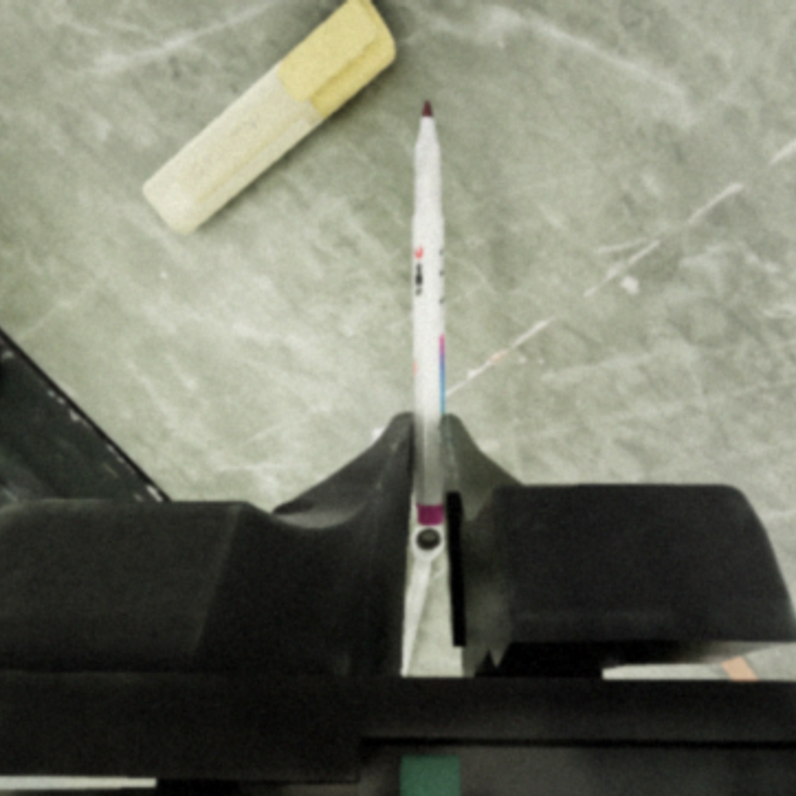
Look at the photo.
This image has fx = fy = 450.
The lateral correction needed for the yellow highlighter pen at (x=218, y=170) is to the left.
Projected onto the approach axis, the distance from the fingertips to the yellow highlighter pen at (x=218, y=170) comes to 11 centimeters.
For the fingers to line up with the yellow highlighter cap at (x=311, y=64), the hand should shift 4 centimeters left.
